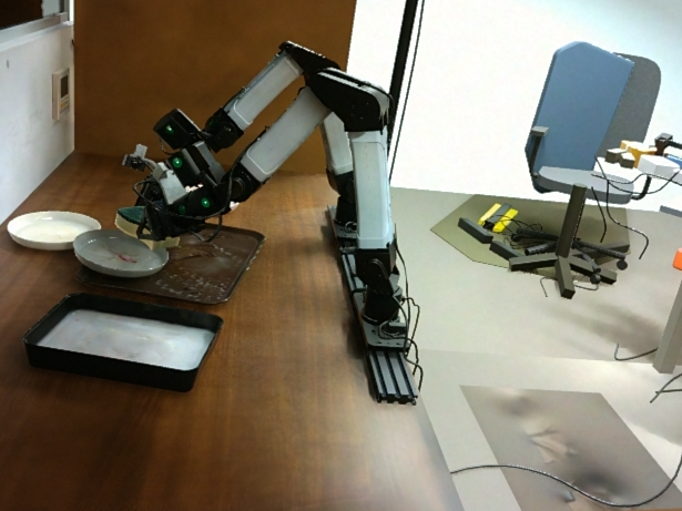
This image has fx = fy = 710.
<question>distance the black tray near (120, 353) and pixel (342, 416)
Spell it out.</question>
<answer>thirty-five centimetres</answer>
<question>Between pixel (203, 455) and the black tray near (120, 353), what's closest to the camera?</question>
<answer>pixel (203, 455)</answer>
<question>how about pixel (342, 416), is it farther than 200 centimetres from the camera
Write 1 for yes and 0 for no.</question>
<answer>0</answer>
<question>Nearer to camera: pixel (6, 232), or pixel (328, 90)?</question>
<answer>pixel (328, 90)</answer>
